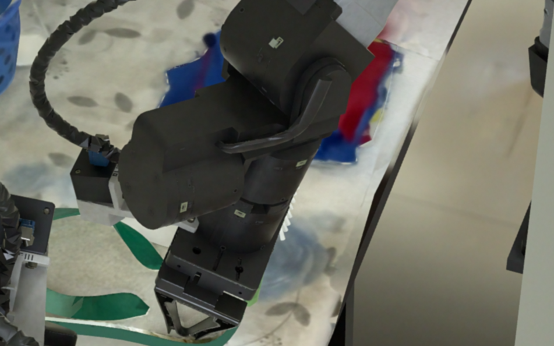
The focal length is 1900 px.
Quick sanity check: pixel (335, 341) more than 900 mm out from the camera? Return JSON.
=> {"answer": true}
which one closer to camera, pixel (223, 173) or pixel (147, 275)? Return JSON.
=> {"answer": "pixel (223, 173)"}
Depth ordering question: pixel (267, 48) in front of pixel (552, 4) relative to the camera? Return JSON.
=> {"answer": true}
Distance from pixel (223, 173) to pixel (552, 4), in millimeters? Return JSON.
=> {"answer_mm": 303}
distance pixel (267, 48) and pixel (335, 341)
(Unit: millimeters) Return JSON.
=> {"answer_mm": 429}
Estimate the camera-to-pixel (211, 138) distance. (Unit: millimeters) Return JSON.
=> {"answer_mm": 1164}
